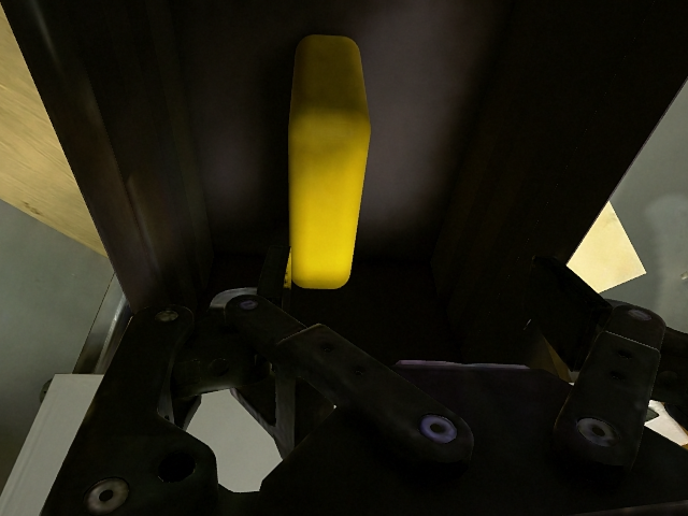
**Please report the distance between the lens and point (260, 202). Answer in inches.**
22.1 in.

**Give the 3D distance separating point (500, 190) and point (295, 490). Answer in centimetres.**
41.8 cm.

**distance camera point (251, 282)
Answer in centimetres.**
59.9 cm.

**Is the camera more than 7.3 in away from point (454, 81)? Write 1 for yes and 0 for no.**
1

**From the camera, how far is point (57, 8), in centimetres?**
23.6 cm.

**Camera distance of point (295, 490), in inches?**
2.7 in.

